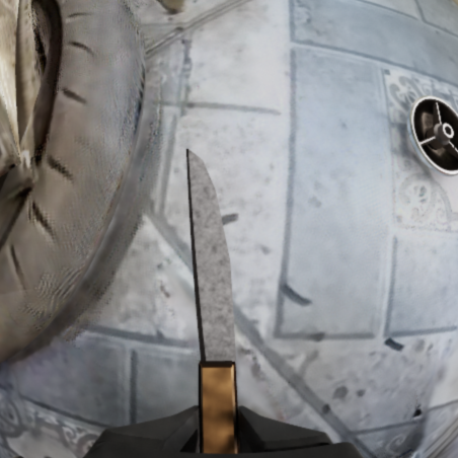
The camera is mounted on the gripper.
Operator: How far off is the round cover seen at 431,144 from the hand's fingertips? Report lengths in inches. Number only.
Robot: 10.3
